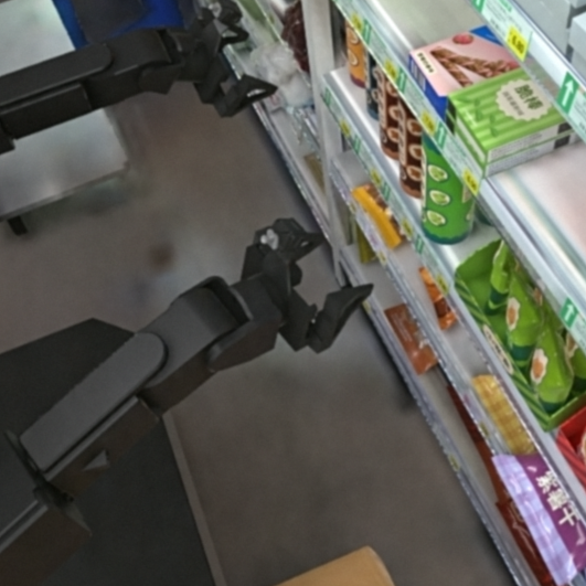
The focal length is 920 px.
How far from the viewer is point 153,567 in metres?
1.421

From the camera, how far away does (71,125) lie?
2.009m

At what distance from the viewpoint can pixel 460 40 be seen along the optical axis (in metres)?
0.957

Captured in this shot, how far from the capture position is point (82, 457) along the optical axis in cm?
84.3

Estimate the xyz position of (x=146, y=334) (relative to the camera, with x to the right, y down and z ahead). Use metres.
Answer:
(-0.134, 0.035, 0.862)

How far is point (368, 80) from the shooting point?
1248 millimetres

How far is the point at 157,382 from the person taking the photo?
0.852 meters

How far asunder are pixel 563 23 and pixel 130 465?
108.1 centimetres

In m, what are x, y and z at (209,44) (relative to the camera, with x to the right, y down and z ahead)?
(-0.109, -0.324, 1.161)

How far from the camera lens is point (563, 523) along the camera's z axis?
1.164 meters

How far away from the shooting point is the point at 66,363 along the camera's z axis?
1.603 metres

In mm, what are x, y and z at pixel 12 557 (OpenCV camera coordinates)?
(-231, 213, 810)

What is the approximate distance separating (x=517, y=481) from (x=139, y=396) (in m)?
0.545

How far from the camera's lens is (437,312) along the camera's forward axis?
1.353 m
